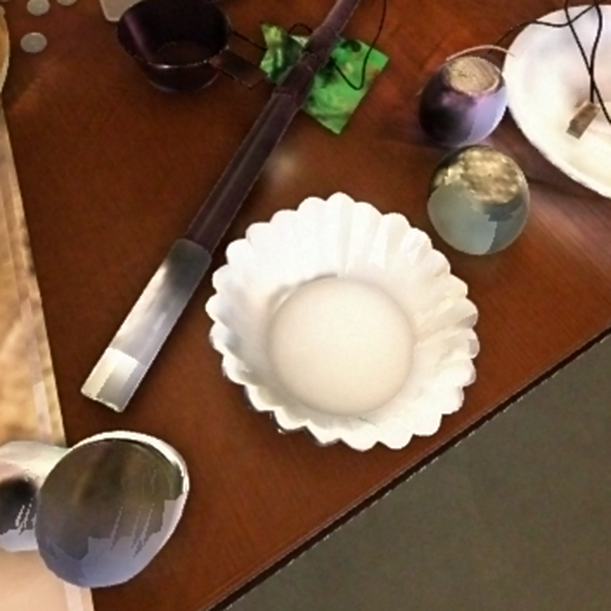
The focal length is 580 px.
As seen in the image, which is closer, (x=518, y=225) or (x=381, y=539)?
(x=518, y=225)

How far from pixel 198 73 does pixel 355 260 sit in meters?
0.20

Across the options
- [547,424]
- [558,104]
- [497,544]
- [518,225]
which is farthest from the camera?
[547,424]

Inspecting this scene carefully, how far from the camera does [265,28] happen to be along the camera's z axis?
17.89 inches

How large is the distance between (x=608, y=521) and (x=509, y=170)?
3.151 ft

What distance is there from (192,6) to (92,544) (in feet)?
1.31

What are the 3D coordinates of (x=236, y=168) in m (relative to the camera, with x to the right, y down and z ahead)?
(-0.050, -0.100, 0.405)

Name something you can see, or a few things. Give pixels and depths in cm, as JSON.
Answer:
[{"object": "white fluted container", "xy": [312, 334], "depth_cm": 38.4}, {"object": "long dark rod", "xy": [231, 192], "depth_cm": 39.9}]

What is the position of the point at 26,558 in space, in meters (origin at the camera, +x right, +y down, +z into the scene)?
(-0.148, 0.130, 0.338)

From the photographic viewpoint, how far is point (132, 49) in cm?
45.1

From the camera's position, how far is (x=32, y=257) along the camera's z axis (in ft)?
1.33

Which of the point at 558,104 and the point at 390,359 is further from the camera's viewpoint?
the point at 558,104

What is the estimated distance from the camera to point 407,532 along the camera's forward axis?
3.568ft

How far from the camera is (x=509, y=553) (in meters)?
1.08

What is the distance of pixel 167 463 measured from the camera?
1.026 feet

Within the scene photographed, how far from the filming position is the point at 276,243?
14.45 inches

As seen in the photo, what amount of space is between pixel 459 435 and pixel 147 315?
0.21 meters

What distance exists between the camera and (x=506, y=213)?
35.8 centimetres
